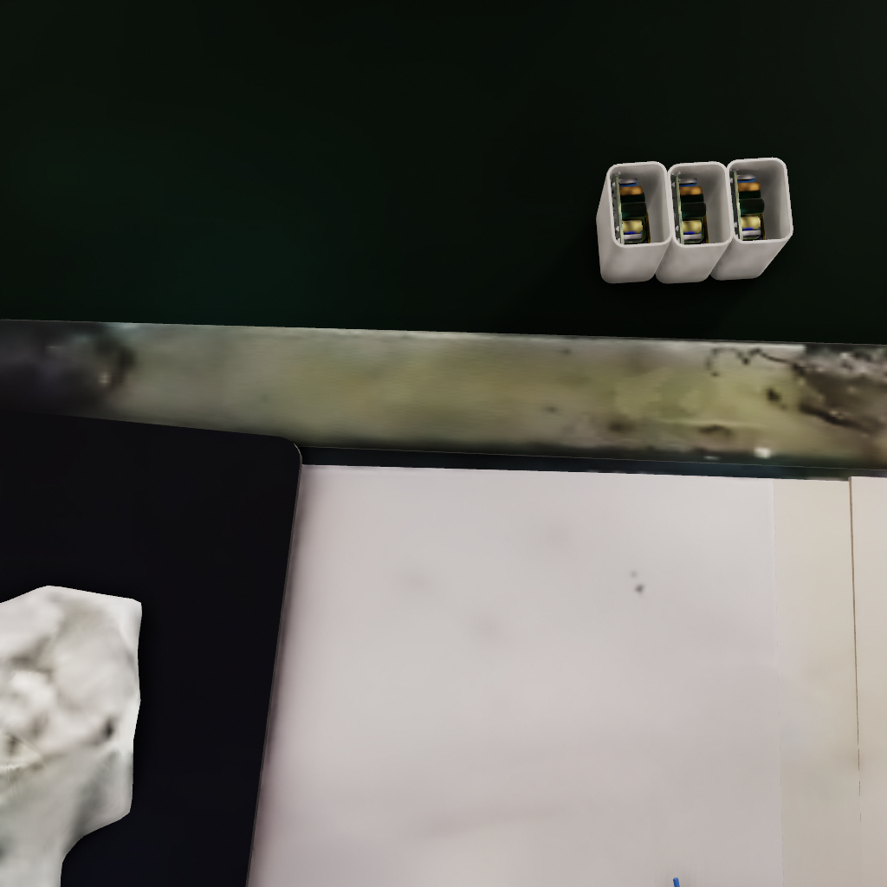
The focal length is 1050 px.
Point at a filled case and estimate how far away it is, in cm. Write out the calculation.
Location: (691, 239)
Opposite edges: (671, 220), (732, 227)
Apparent size = sqrt((732 - 671)**2 + (227 - 220)**2) = 61 px
Real size ~ 2.5 cm
Depth = focal length * real size / apparent size = 1050 * 2.5 / 61 = 43.0 cm
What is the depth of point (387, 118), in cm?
49.5
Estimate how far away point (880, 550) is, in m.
0.432
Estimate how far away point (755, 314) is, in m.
0.471
